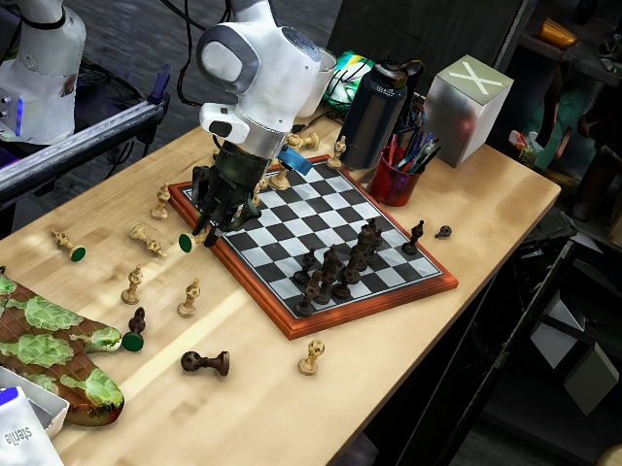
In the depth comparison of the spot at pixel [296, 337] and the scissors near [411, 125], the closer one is the spot at pixel [296, 337].
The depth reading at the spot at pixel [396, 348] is 1.8 meters.
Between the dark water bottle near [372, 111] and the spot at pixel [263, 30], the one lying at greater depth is the dark water bottle near [372, 111].
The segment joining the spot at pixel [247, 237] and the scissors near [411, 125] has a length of 0.4 meters.
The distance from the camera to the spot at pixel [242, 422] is 1.6 meters.
